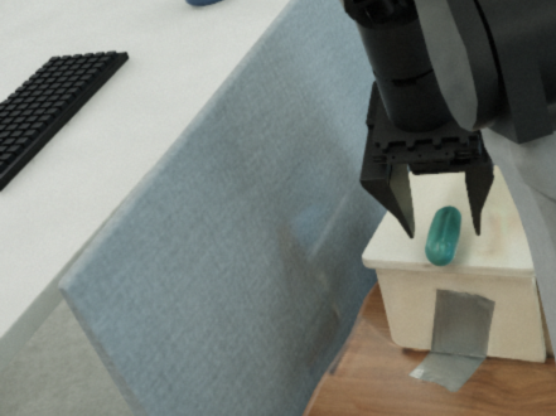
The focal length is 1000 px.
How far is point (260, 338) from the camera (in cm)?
85.4
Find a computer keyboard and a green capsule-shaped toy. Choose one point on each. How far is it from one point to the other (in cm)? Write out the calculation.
Computer keyboard: at (33, 101), depth ≈ 134.8 cm
Green capsule-shaped toy: at (443, 245), depth ≈ 77.5 cm
Offset across the image ≈ 50.6 cm
Depth offset = 134.8 − 77.5 = 57.3 cm
Distance = √(offset across the image² + depth offset²) = √(50.6² + 57.3²) = 76.4 cm
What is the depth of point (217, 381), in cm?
78.9
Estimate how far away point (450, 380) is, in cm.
82.6
